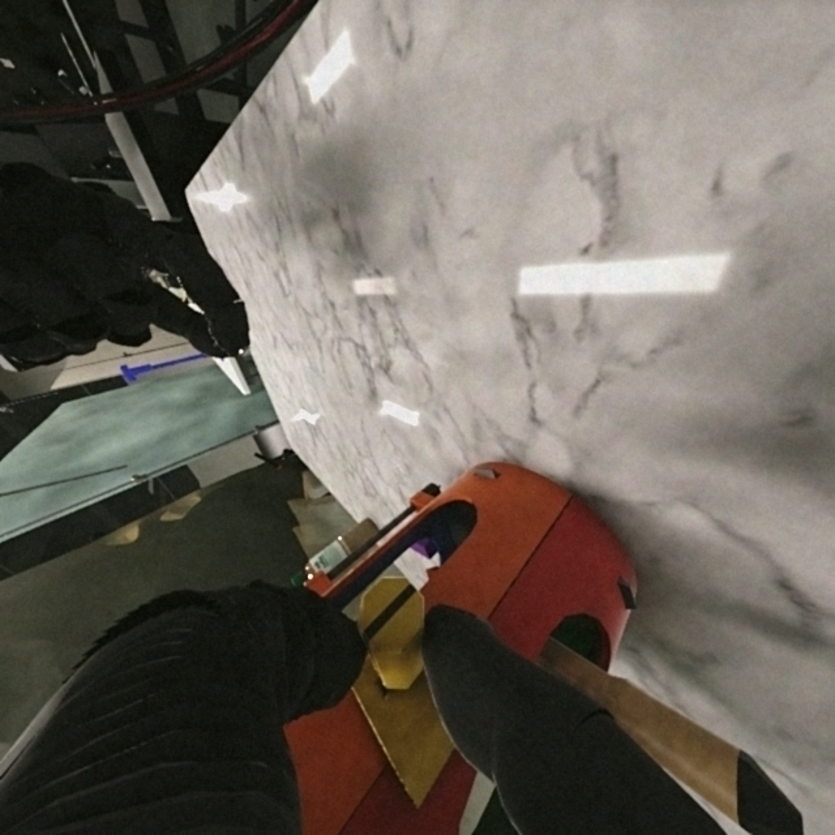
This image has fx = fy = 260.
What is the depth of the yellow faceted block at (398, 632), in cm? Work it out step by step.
True size ≈ 1.5 cm
Endpoints: (359, 632), (422, 632)
Size in the image = 422 - 359 = 63 px
Distance = focal length · true size / size in the image = 260 · 1.5 / 63 = 6.2 cm
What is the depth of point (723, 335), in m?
0.096
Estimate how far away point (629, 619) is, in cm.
17.9
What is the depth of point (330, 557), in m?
0.486
